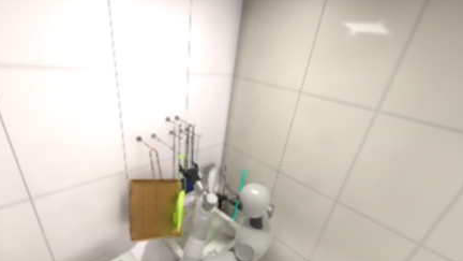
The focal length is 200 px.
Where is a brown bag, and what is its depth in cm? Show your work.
Position in the image: (146, 212)
Edge pixels: (150, 179), (157, 239)
Size in pixels = sqrt((157 - 150)^2 + (239 - 179)^2) = 60 px
Real size: about 39.3 cm
Distance = focal length * real size / size in pixels = 200 * 39.3 / 60 = 131.0 cm
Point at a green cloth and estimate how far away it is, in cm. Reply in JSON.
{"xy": [180, 197], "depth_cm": 131.6}
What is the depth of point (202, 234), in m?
0.945
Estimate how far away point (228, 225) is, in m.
1.828
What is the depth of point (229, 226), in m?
1.820
